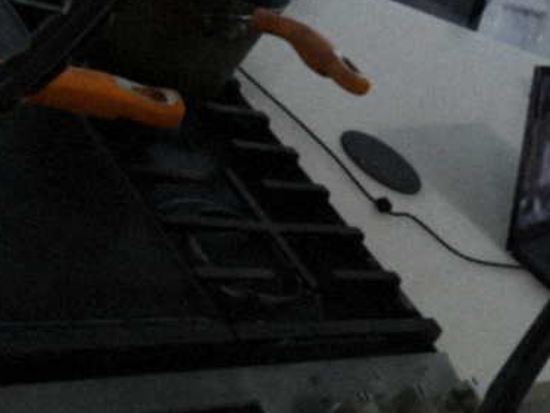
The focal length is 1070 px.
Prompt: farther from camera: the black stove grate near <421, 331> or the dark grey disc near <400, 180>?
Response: The dark grey disc is the more distant one.

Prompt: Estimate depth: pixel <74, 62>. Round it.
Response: Looks like 1.1 metres.

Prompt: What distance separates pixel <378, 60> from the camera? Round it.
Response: Pixel <378, 60> sits about 1.6 metres away.

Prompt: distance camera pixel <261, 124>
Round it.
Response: 1.1 metres, roughly.

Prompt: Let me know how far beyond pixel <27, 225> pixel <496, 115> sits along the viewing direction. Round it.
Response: Something like 1.0 metres.

